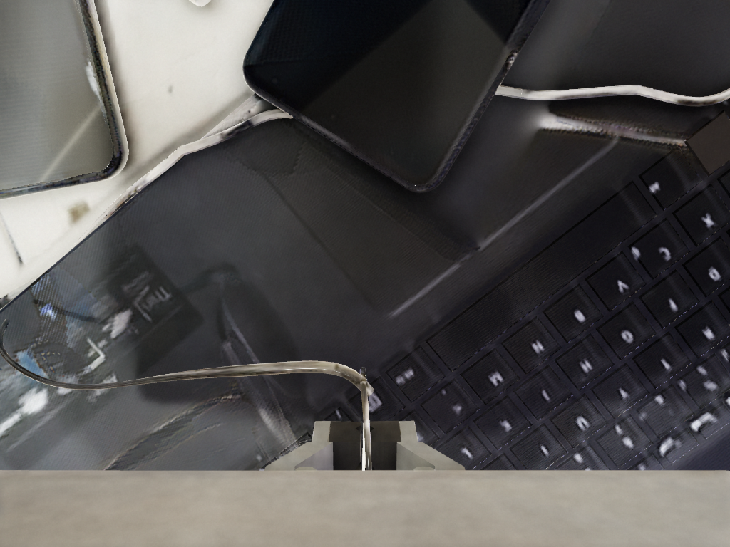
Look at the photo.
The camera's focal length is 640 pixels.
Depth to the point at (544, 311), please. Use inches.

9.3

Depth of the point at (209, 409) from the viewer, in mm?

242

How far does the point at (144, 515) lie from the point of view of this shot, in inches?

5.4

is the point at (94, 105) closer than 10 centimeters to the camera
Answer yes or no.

No.

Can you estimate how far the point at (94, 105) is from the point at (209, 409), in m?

0.116

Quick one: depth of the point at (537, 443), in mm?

246

